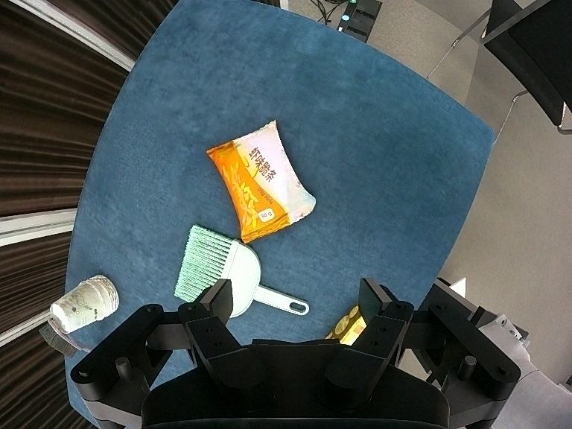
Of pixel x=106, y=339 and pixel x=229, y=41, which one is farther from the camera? pixel x=229, y=41
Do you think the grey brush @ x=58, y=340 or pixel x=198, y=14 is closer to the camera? grey brush @ x=58, y=340
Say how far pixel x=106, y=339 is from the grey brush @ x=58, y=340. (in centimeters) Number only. 34.6
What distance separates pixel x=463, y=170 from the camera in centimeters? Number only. 30.2
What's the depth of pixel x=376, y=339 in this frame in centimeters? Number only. 6.8
